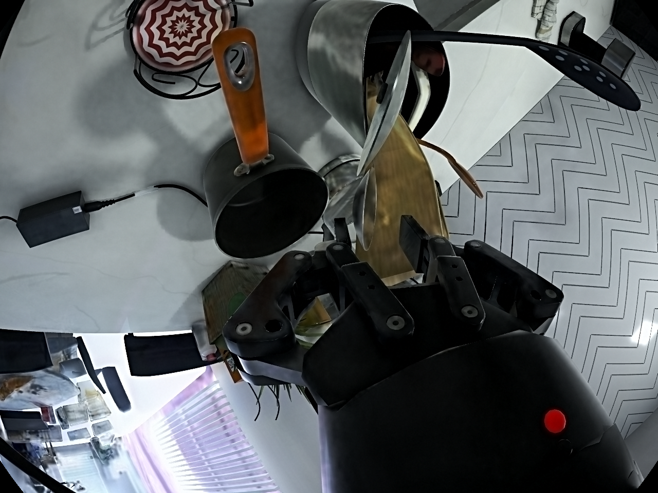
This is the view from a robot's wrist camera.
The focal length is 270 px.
- How far is the black power adapter at (x=37, y=216) from me, looking through this camera? (Unit: inches) A rough figure will do. Digits only.
= 8
- Is the small pot at (x=264, y=182) further away from the camera than the red utensil at (x=425, y=61)? Write 1 for yes and 0 for no.
= 1
- Please determine whether the wire caddy at (x=129, y=22) is closer to the camera than the black slotted spoon at (x=563, y=56). Write 1 for yes and 0 for no.
= 1
- Tell which is farther away: the silver utensil at (x=394, y=101) or the metal ladle at (x=365, y=193).
= metal ladle
- How far does the point at (x=440, y=290) lie from the point of view of this shot? (Unit: inches) A rough figure will do. Digits only.
= 4
- Along the viewing direction, how far away is the point at (x=444, y=267)? (Unit: inches) A rough figure will do. Digits only.
= 4
- Which of the point at (x=182, y=281) or the point at (x=114, y=158) is the shorter distance from the camera?
= point at (x=114, y=158)
